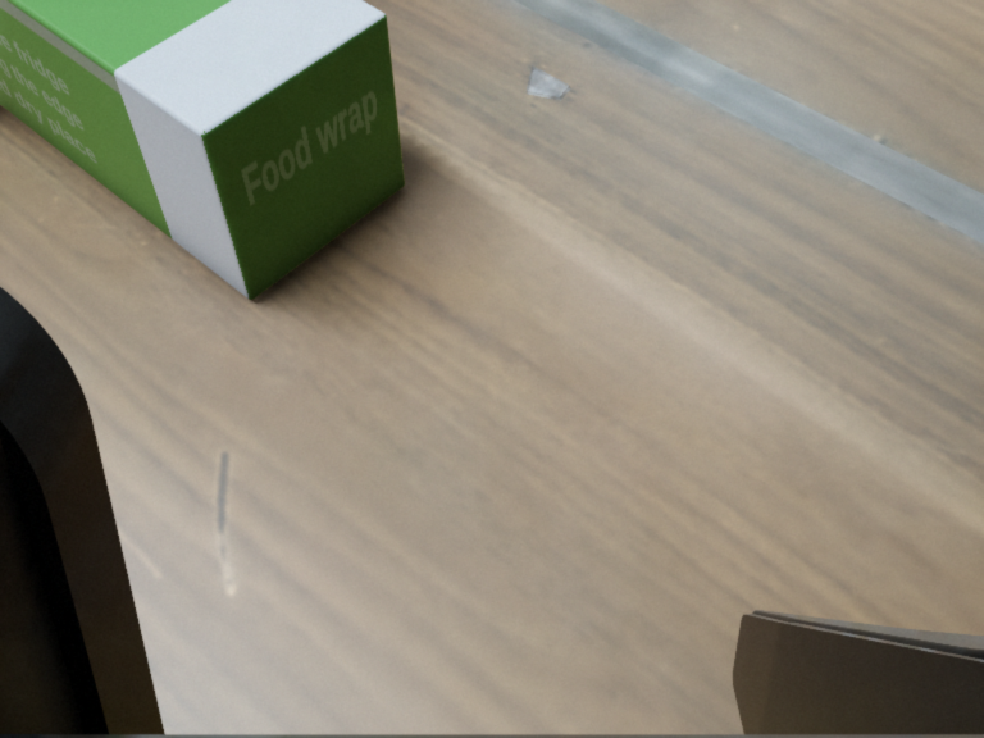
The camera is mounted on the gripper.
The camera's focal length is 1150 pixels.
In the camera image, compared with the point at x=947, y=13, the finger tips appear lower.
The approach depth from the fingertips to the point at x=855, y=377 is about 139 millimeters.
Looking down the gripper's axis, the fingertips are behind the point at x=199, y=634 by 77 millimeters.
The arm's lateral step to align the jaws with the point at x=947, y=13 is 155 millimeters to the right.
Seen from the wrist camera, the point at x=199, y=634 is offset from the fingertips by 56 millimeters to the left.
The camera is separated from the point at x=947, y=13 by 372 millimeters.
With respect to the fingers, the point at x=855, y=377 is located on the right.
